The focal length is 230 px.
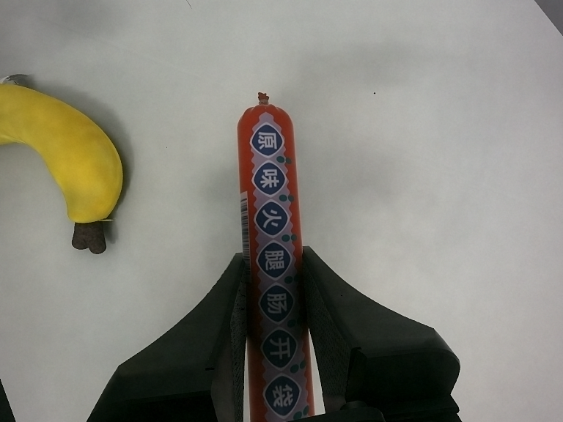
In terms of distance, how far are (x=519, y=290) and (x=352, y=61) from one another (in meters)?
0.238

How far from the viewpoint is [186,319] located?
0.066 metres

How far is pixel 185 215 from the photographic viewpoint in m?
0.204

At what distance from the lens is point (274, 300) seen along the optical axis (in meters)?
0.092

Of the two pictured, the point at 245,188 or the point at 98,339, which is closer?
the point at 245,188

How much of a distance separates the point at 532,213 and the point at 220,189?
0.262 m

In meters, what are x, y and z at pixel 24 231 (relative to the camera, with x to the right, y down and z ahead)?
(-0.234, 0.019, 0.210)

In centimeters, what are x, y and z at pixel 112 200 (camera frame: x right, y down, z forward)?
(-14.1, -0.9, 19.2)

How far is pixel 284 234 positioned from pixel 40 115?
8.22 inches

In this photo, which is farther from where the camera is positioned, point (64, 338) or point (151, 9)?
point (151, 9)

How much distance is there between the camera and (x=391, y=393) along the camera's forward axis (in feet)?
0.166

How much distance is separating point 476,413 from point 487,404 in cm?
1.1

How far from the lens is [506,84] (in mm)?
201

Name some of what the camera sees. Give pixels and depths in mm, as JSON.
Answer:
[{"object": "red wrapped sausage stick", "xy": [272, 172], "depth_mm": 98}, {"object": "yellow plush banana", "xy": [67, 160], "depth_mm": 168}]

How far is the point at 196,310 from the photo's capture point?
7.0cm

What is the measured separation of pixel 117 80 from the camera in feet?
0.723

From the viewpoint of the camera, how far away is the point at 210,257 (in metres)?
0.199

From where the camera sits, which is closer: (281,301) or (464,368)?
(281,301)
